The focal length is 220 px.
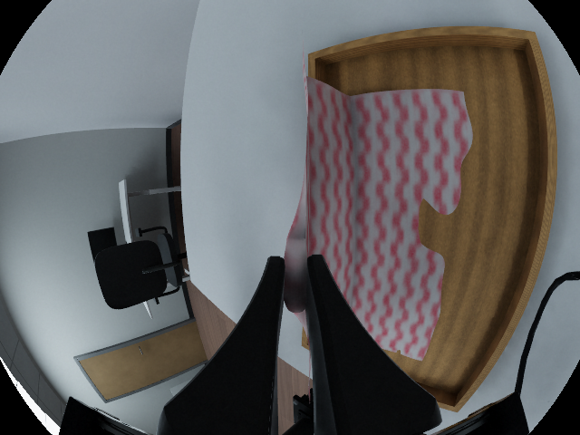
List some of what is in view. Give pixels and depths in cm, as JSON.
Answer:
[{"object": "wooden tray", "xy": [497, 117], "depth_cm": 9.5}, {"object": "pink striped towel", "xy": [369, 264], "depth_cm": 18.1}]

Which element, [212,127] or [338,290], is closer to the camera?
[338,290]

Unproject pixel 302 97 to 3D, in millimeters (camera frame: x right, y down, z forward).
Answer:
(13, -129, 215)

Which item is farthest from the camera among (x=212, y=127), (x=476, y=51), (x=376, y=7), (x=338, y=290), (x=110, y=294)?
(x=110, y=294)

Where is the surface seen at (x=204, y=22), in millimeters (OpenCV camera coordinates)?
(-197, -449, 344)

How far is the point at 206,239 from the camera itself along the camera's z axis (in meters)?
0.42

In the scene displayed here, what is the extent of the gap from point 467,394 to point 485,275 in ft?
0.38

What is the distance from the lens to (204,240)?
42.9 cm

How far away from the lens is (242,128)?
0.955ft

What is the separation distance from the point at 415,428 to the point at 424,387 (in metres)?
0.21

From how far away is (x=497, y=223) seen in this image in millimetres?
108

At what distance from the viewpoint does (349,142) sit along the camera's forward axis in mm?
167

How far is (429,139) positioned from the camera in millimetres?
135

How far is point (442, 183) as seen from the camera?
0.13 metres

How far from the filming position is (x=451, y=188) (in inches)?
5.10

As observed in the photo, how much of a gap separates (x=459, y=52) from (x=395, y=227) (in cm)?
15.3

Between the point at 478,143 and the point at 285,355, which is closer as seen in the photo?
the point at 478,143

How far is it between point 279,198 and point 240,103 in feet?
0.51
